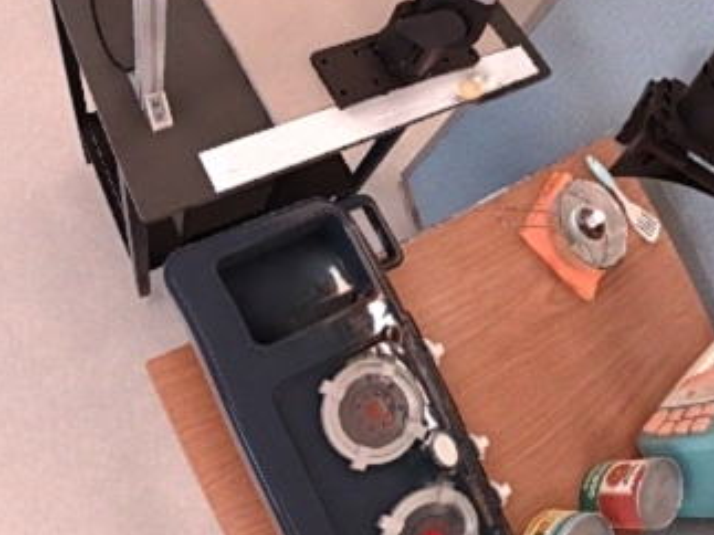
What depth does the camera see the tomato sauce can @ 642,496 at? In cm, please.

It's 44.0 centimetres away.

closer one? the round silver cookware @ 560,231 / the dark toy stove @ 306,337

The dark toy stove, it seems.

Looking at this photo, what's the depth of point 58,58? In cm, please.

The depth is 118.8 centimetres.

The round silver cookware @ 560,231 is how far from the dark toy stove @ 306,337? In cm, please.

~28.2 centimetres

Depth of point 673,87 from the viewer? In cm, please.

Around 46.9 centimetres.

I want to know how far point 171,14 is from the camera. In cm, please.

51.6 centimetres from the camera.

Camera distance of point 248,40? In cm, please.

About 52.3 centimetres.

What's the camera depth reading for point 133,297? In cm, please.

The camera is 110.4 centimetres from point 133,297.

